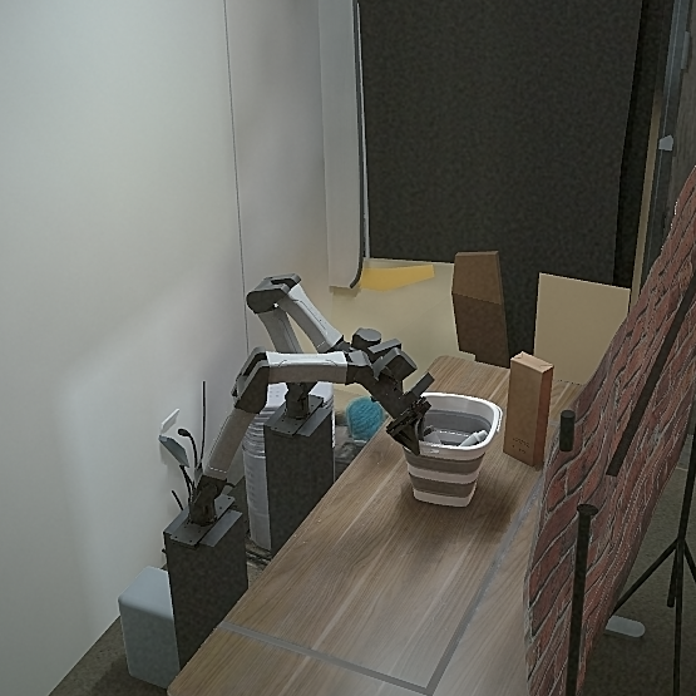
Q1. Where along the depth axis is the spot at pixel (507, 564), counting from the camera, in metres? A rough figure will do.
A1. 2.7m

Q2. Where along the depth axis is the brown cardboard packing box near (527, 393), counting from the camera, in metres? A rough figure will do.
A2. 3.0m

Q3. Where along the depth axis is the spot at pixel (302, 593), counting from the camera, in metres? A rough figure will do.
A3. 2.6m

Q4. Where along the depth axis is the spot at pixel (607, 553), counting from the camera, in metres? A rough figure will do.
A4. 2.3m

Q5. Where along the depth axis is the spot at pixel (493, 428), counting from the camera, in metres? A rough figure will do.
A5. 2.8m

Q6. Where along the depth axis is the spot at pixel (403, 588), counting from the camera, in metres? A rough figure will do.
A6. 2.7m

